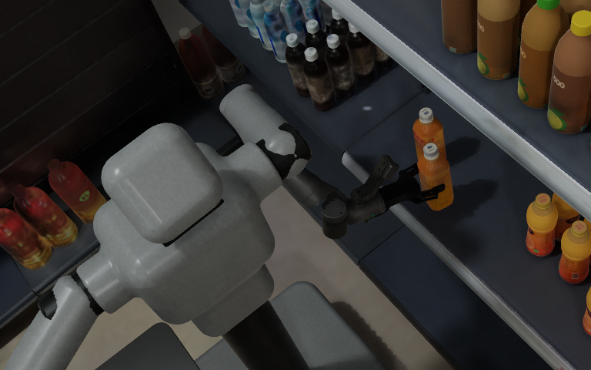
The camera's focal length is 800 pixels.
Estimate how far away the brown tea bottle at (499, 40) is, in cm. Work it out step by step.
Actual size ~ 5.9 cm
Endpoints: (478, 40), (517, 40)
Size in pixels = 517 - 478 = 39 px
Depth = focal length * actual size / size in pixels = 800 * 5.9 / 39 = 121.0 cm
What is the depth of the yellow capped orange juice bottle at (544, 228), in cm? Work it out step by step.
Actual size ~ 5.6 cm
Endpoints: (528, 228), (554, 229)
Size in pixels = sqrt((554 - 528)**2 + (229 - 228)**2) = 26 px
Depth = focal length * actual size / size in pixels = 800 * 5.6 / 26 = 172.3 cm
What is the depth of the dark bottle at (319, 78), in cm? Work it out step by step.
Actual size ~ 6.4 cm
Endpoints: (307, 82), (330, 75)
Size in pixels = sqrt((330 - 307)**2 + (82 - 75)**2) = 24 px
Depth = focal length * actual size / size in pixels = 800 * 6.4 / 24 = 213.3 cm
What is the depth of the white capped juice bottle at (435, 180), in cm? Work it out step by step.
Actual size ~ 7.4 cm
Endpoints: (420, 184), (450, 178)
Size in pixels = sqrt((450 - 420)**2 + (184 - 178)**2) = 31 px
Depth = focal length * actual size / size in pixels = 800 * 7.4 / 31 = 191.0 cm
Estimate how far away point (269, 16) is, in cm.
219.1
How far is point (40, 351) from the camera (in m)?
1.303
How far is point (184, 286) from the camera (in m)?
1.364
